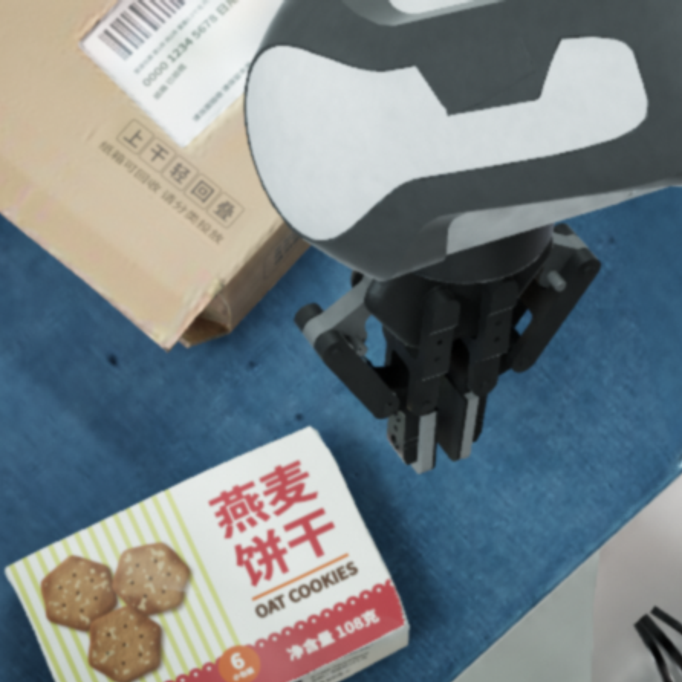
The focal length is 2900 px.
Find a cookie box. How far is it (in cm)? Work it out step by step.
Position in the image: (118, 604)
Endpoints: (52, 676), (369, 532)
Apparent span = sqrt((369 - 52)^2 + (676 - 532)^2) = 348 px
Real span: about 15.1 cm
Depth = focal length * real span / apparent span = 2900 * 15.1 / 348 = 125.8 cm
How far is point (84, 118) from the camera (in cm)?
128.9
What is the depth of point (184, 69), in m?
1.294
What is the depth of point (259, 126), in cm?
92.9
